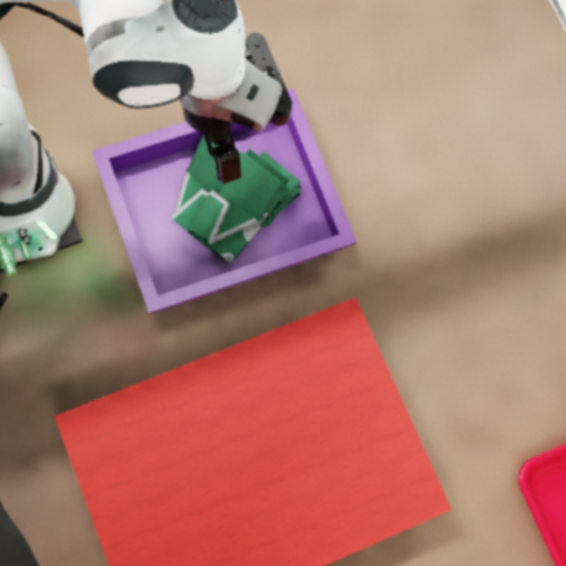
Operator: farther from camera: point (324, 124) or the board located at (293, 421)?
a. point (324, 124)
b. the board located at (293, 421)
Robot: a
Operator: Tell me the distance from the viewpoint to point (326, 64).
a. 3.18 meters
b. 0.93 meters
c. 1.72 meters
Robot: c
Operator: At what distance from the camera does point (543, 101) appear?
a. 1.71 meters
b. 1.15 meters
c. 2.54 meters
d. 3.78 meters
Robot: a
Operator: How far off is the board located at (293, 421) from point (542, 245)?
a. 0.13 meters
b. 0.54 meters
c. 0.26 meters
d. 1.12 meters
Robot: b
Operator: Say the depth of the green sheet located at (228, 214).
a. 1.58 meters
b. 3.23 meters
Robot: a
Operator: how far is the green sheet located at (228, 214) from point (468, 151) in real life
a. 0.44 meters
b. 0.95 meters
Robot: a
